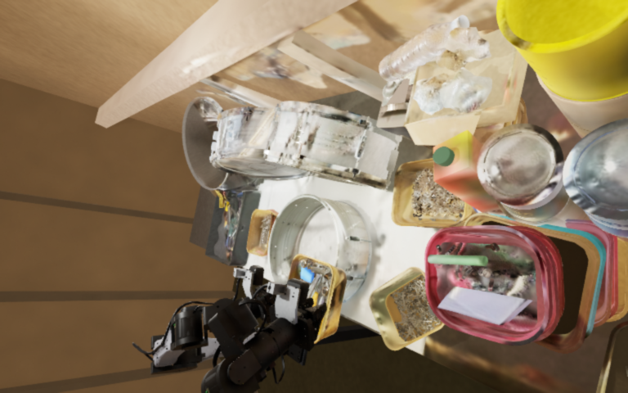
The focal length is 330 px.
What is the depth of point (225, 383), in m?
0.50
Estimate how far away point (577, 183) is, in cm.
34.8
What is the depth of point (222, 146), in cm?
108.3
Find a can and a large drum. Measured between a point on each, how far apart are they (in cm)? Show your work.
Can: at (533, 212), depth ≈ 43.6 cm
Large drum: at (353, 146), depth ≈ 76.8 cm
Gap in the image plane ≈ 23.9 cm
Depth gap = 76.8 − 43.6 = 33.2 cm
Straight-line distance = √(gap in the image plane² + depth gap²) = √(23.9² + 33.2²) = 40.9 cm
